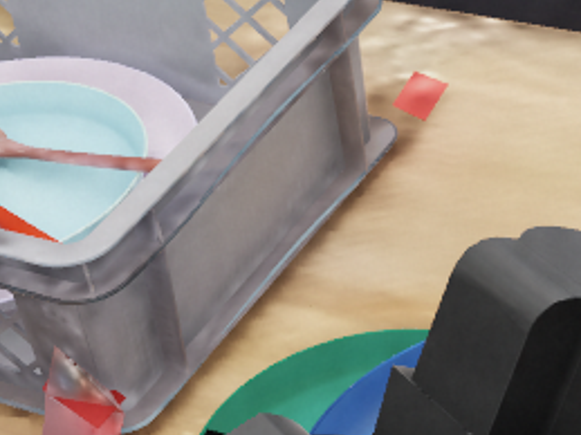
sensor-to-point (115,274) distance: 1028 mm
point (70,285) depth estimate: 1026 mm
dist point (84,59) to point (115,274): 331 mm
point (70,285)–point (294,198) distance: 192 mm
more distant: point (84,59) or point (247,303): point (84,59)
